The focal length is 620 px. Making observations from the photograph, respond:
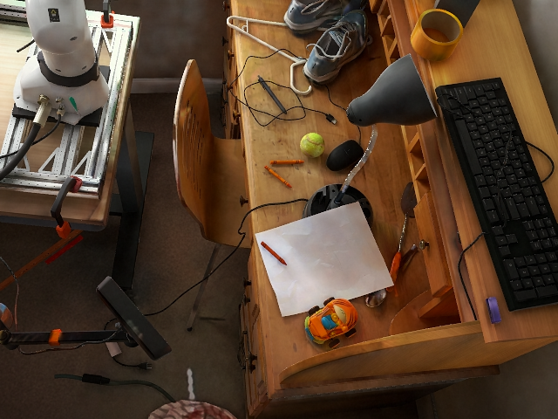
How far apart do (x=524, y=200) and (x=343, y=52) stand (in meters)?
0.727

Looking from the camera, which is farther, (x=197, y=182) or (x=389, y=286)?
(x=197, y=182)

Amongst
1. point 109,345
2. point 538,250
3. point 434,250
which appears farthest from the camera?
point 109,345

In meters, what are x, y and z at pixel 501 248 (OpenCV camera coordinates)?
(0.381, 0.066, 1.054)

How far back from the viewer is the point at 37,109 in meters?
1.478

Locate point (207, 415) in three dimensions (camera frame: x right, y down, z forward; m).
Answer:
(-0.227, 0.656, 1.970)

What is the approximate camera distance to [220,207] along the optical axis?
1884 millimetres

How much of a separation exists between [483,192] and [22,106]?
3.515 feet

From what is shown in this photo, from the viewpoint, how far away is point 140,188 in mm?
2079

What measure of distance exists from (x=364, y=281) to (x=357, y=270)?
3.1 centimetres

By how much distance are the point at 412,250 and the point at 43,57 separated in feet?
3.200

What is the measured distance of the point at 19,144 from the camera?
145.7cm

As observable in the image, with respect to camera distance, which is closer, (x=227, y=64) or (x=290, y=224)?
(x=290, y=224)

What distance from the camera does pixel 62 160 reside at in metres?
1.456

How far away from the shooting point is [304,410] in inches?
73.21

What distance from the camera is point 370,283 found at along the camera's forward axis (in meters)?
1.432

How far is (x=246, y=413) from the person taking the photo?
1.983m
